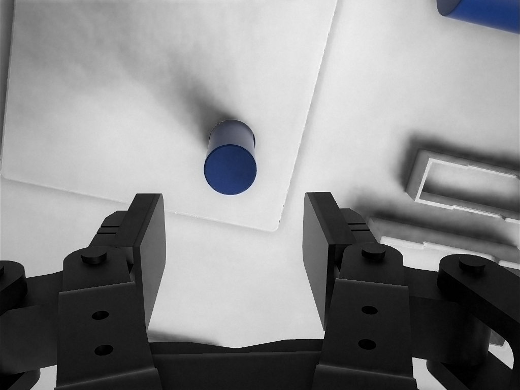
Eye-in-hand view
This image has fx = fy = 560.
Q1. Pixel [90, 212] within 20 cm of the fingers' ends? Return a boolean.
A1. true

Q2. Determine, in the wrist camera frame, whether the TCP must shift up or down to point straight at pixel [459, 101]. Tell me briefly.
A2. Should be up.

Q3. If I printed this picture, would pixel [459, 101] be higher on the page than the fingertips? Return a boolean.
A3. True.

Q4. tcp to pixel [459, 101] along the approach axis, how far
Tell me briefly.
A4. Close to 7.0 cm.

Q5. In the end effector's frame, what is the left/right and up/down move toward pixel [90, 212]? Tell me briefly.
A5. The gripper should go 5.8 cm left and 2.1 cm down.

